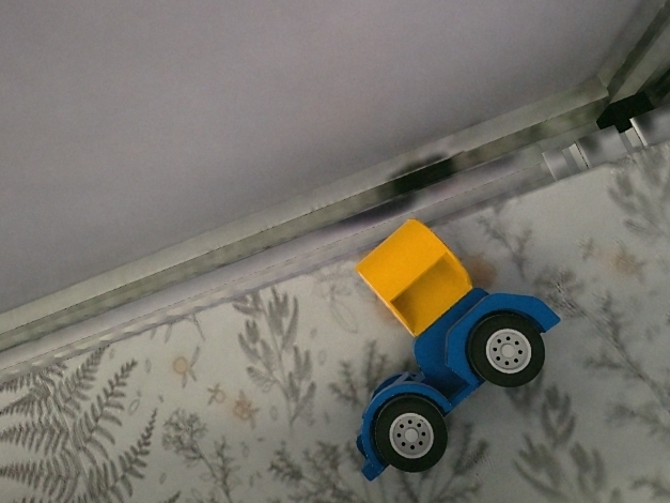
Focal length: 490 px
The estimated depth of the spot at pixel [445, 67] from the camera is 23.5 centimeters.
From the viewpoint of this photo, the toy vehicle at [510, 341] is 18.5 centimeters away.
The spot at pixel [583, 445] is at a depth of 22.2 centimeters.
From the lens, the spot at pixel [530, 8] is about 21.2 centimeters away.
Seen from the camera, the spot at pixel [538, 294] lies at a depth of 23.8 centimeters.
